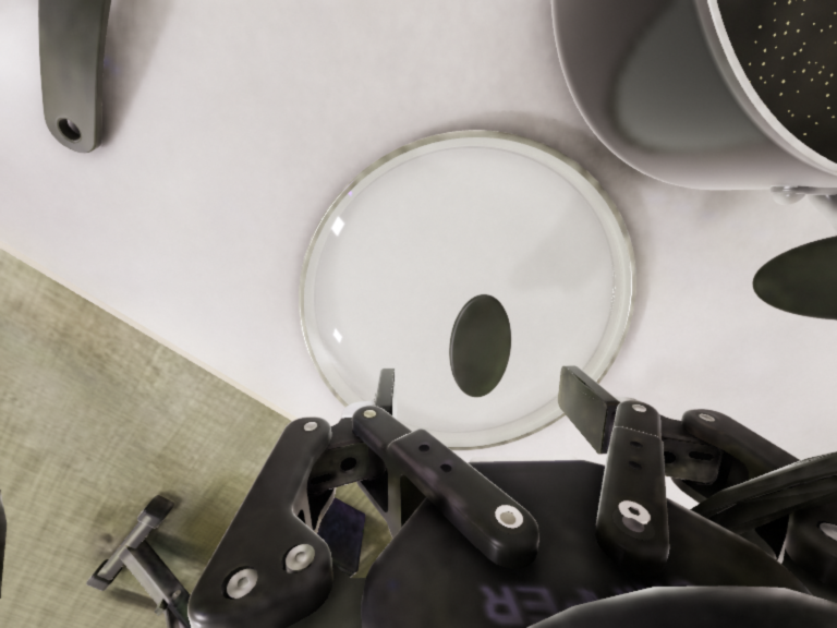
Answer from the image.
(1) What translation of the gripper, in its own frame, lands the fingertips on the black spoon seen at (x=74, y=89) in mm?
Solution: 213 to the left, 145 up, 56 forward
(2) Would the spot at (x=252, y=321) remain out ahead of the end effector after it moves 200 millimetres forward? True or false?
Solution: false
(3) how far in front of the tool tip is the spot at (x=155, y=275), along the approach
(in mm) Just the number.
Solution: 84
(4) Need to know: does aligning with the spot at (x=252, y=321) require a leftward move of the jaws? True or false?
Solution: true
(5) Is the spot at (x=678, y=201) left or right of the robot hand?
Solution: right
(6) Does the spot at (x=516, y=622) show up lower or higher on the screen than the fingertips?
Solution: lower
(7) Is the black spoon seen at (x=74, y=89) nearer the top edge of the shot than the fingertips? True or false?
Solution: true
